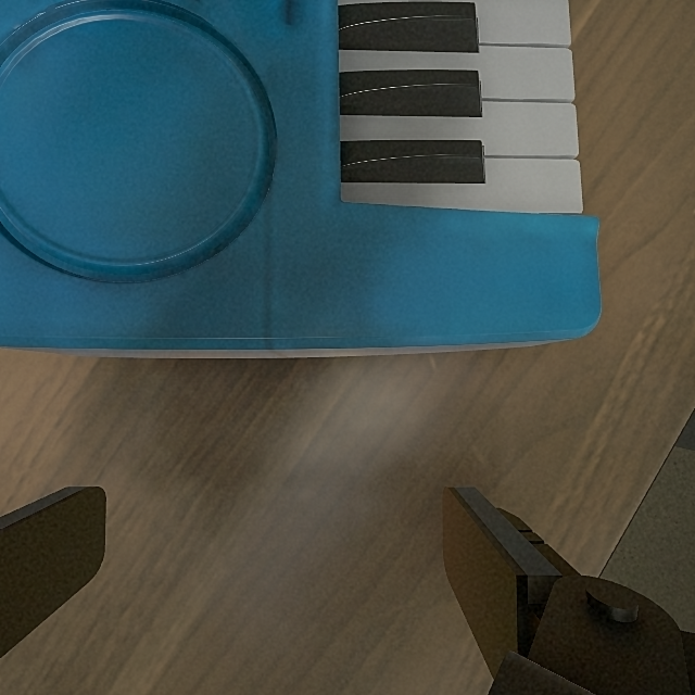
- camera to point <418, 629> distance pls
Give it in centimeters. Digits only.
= 11
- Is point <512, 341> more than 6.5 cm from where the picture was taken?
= yes
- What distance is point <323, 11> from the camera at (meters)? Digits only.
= 0.08
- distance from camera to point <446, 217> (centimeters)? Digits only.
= 8
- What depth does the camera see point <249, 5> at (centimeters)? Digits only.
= 8
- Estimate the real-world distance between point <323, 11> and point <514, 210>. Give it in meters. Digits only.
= 0.07
